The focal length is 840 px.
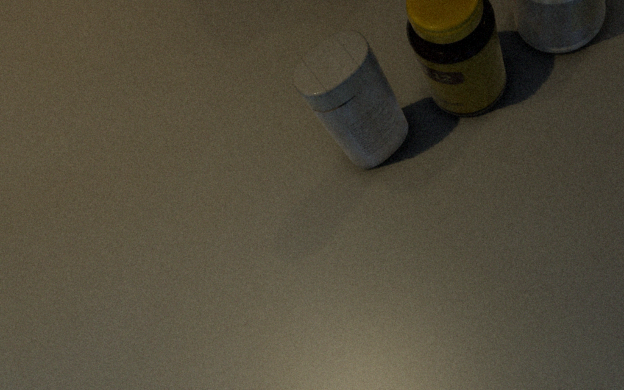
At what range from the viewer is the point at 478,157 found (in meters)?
0.531

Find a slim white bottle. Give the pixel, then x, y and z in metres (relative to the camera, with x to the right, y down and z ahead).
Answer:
[375,133], at (0.038, -0.037, 0.507)

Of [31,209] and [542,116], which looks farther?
[31,209]

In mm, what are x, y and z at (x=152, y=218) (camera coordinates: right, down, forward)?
(-111, 16, 588)

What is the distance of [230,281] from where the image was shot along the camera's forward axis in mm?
556

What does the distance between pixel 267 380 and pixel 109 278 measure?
138 millimetres

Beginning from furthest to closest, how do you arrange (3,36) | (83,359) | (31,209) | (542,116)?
(3,36) → (31,209) → (83,359) → (542,116)

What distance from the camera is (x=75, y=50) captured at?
25.73 inches

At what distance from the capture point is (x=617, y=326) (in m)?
0.477

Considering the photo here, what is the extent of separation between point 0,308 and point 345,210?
0.261 metres

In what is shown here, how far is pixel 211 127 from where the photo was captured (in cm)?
59.6

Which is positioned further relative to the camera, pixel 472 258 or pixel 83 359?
pixel 83 359

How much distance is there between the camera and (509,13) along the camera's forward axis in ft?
1.820

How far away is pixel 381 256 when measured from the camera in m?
0.530

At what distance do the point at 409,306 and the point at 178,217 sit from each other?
174 millimetres

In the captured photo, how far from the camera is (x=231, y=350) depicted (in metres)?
0.541

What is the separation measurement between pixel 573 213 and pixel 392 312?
0.405ft

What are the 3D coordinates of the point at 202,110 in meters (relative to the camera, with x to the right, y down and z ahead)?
(-0.079, -0.060, 0.603)
